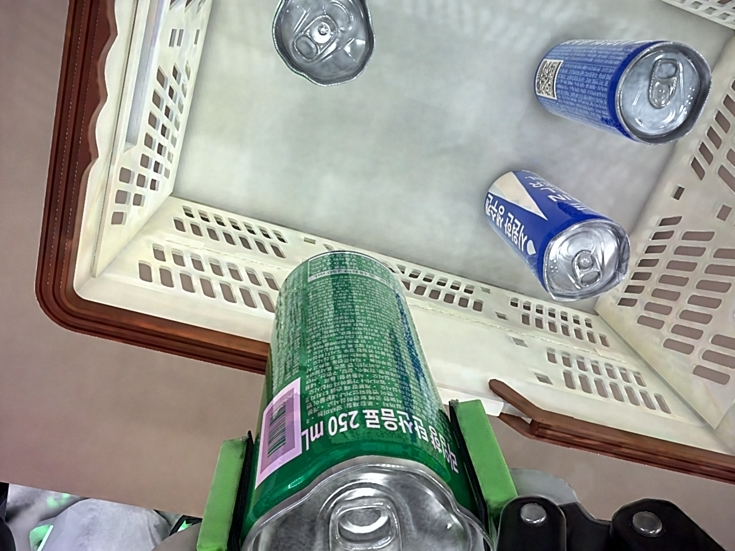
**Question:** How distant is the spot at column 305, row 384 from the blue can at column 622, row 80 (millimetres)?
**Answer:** 250

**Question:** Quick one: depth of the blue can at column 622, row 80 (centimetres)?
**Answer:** 30.1

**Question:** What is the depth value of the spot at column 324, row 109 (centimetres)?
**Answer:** 42.6

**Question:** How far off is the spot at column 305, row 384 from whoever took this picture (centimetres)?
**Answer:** 14.3

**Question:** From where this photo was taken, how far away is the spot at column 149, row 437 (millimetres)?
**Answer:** 529

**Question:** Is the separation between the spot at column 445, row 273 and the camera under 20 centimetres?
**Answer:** no

